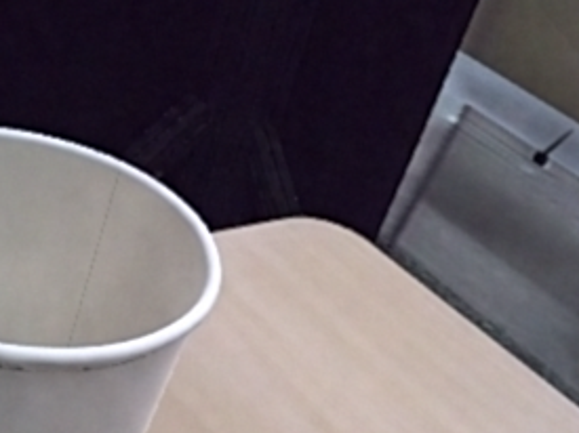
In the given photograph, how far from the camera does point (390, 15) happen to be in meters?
1.612

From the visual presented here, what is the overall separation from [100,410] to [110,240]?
66 millimetres

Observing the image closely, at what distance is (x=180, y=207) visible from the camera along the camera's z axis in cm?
27.4

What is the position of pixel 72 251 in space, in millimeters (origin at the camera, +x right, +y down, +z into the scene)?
(-54, 9, 293)

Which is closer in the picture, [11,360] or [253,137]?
[11,360]

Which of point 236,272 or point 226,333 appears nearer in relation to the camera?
point 226,333

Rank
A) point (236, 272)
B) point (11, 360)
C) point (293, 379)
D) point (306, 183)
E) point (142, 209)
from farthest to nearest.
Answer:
point (306, 183) → point (236, 272) → point (293, 379) → point (142, 209) → point (11, 360)

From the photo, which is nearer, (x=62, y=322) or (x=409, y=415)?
(x=62, y=322)

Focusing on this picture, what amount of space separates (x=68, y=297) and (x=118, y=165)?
0.128 feet

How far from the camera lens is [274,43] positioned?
1552mm

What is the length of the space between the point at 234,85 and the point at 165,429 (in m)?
1.235

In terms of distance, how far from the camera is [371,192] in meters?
1.678

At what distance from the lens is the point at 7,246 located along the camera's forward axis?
0.293 meters

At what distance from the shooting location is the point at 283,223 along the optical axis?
1.702 feet

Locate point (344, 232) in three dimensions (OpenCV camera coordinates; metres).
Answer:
(0.025, 0.007, 0.529)

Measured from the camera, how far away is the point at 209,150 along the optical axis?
1630 millimetres

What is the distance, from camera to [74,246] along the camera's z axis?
0.292 metres

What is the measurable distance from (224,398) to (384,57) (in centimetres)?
127.3

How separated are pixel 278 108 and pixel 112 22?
1.078ft

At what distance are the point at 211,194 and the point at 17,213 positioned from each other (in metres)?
1.351

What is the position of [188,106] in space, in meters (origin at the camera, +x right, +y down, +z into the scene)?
(-0.136, -0.149, 1.586)

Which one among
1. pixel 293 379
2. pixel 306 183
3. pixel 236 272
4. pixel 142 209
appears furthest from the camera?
pixel 306 183

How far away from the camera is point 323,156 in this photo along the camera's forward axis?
5.688 feet
